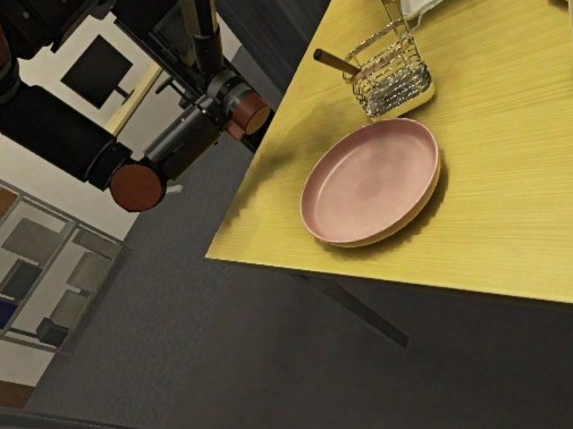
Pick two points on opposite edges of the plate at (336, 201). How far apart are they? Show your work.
Real size ≈ 20.8 cm
Opposite edges: (316, 238), (427, 127)
Apparent size = sqrt((427 - 316)^2 + (238 - 127)^2) = 157 px
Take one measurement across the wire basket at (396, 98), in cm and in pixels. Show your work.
Real size ≈ 12.4 cm
Opposite edges: (368, 38), (407, 111)
Apparent size = sqrt((407 - 368)^2 + (111 - 38)^2) = 83 px
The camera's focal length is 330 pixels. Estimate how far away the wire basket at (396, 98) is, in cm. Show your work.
Depth = focal length * real size / apparent size = 330 * 12.4 / 83 = 49.3 cm
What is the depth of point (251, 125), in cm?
60.5
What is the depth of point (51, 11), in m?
0.520
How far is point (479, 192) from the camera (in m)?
0.367
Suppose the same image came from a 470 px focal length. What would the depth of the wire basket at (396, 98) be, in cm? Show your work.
Depth = focal length * real size / apparent size = 470 * 12.4 / 83 = 70.2 cm
